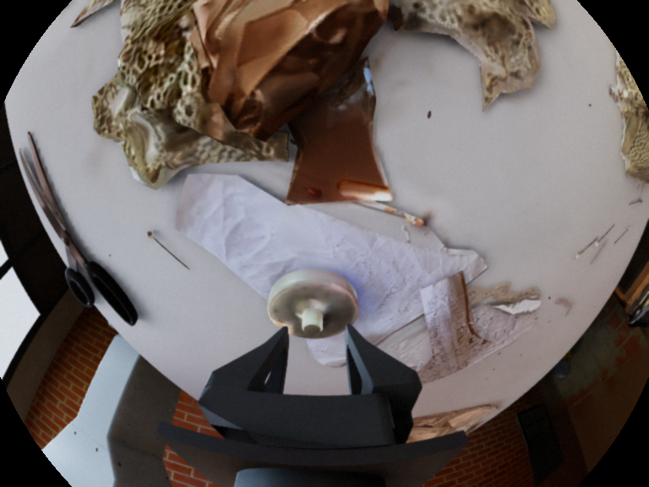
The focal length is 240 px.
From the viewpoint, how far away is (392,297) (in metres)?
0.18

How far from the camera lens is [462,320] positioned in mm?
206

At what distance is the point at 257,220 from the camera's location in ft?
0.48

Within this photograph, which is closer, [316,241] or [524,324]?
[316,241]

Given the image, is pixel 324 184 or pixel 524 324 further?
pixel 524 324

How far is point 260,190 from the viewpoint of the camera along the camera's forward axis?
0.441ft

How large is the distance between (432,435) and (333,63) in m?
0.84

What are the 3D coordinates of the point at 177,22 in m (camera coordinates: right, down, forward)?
(-0.069, -0.104, 0.064)

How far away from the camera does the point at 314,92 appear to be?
0.09m

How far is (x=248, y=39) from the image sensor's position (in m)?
0.07

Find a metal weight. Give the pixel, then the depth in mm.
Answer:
(315, 301), 167 mm

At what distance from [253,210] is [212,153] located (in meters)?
0.04

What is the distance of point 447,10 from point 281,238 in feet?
0.55

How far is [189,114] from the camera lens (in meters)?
0.09

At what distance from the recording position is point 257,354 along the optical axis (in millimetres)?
104

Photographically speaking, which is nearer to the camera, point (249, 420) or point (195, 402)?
point (249, 420)

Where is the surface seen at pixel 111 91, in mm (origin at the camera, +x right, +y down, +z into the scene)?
(-132, -94, 86)

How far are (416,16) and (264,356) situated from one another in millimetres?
184
